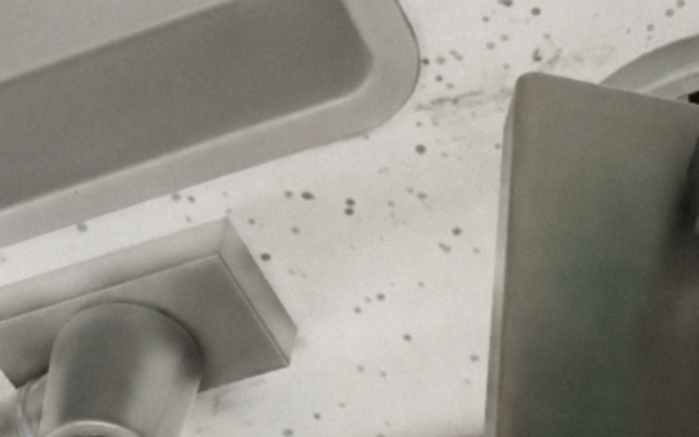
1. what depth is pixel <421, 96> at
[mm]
approximately 560 millimeters
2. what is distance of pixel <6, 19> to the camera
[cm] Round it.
approximately 64 centimeters
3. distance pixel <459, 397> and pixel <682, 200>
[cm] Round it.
approximately 41 centimeters
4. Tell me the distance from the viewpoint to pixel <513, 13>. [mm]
approximately 539 millimeters
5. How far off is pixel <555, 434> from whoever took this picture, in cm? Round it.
approximately 20 centimeters
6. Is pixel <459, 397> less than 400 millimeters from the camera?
no
